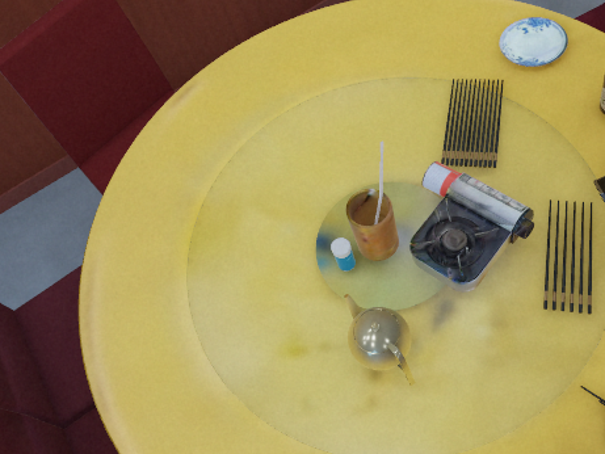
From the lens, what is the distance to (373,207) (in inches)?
67.48

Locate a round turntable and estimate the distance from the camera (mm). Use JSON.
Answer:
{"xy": [286, 333], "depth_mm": 1702}

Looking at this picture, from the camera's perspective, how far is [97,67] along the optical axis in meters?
2.324

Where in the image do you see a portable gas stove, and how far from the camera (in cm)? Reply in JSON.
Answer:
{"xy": [449, 232], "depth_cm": 164.2}

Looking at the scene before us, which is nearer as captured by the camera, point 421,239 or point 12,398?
point 421,239

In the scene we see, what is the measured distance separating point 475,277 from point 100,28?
1.393 meters

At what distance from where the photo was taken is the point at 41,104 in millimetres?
2264

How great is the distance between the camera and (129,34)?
2335 millimetres

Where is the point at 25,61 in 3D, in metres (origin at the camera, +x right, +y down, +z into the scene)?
(-0.823, -0.494, 2.160)

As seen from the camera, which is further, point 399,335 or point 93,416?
point 93,416

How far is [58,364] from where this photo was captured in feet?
7.062

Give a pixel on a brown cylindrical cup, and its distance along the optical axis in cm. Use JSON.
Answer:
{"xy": [378, 236], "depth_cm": 164.0}

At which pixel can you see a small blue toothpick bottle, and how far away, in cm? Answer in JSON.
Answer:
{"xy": [345, 263], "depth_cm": 170.7}

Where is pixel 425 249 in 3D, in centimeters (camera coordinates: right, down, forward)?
(26.8, 4.9, 164.8)

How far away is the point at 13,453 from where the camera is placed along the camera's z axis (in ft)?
5.662

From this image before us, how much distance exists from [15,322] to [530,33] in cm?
169.0

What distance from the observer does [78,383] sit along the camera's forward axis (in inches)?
83.05

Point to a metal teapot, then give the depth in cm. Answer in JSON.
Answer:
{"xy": [387, 350], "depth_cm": 153.0}

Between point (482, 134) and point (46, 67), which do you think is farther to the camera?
point (46, 67)

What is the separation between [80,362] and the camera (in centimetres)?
214.1

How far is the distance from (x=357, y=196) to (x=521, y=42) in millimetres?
694

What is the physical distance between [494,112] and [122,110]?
124.5cm
